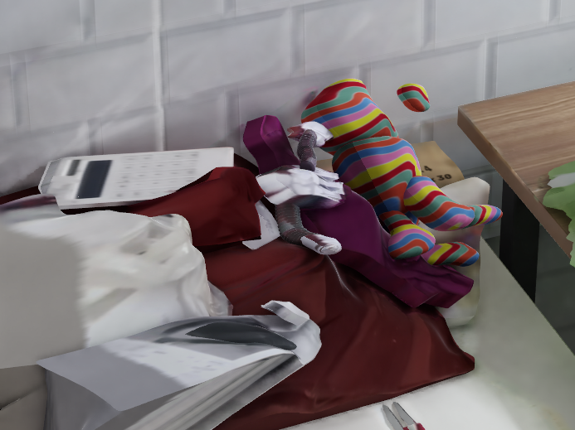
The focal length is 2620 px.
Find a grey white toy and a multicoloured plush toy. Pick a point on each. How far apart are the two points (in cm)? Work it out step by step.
Grey white toy: at (309, 189), depth: about 269.8 cm
Multicoloured plush toy: at (387, 177), depth: about 276.7 cm
Offset in the image plane: about 7.7 cm
Depth offset = 276.7 - 269.8 = 6.9 cm
Total distance = sqrt(offset in the image plane^2 + depth offset^2) = sqrt(7.7^2 + 6.9^2) = 10.3 cm
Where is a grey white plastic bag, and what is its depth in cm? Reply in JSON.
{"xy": [130, 399], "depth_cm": 245.9}
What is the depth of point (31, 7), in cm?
267.9
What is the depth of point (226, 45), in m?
2.808
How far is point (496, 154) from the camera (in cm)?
286.5
